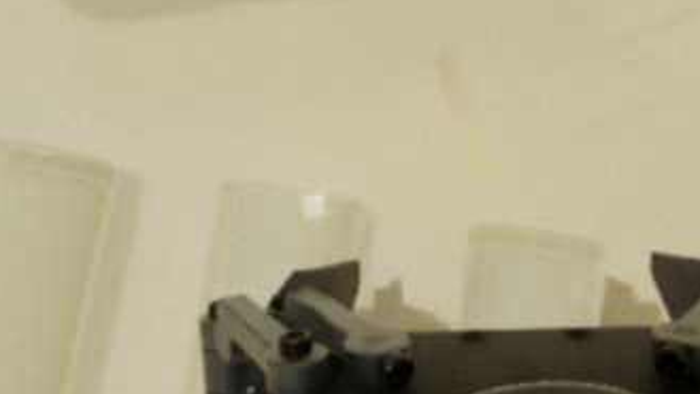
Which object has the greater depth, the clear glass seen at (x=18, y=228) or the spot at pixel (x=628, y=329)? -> the clear glass seen at (x=18, y=228)
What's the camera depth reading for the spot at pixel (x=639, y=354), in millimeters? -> 124 mm
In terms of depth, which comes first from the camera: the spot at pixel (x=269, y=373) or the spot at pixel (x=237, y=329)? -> the spot at pixel (x=269, y=373)
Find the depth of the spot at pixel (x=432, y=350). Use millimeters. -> 134 mm
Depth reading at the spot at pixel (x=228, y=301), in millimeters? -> 151 mm
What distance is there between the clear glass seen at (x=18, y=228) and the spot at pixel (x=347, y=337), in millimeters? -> 208 mm
